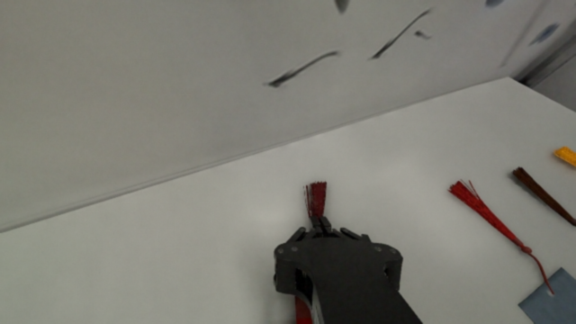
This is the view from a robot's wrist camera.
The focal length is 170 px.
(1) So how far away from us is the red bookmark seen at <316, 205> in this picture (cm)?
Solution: 19.5 cm
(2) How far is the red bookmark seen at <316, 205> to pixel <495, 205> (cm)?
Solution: 21.7 cm
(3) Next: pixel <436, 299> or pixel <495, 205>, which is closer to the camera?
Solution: pixel <436, 299>
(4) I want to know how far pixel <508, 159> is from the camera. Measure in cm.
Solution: 24.6 cm
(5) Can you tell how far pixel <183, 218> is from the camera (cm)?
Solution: 19.4 cm
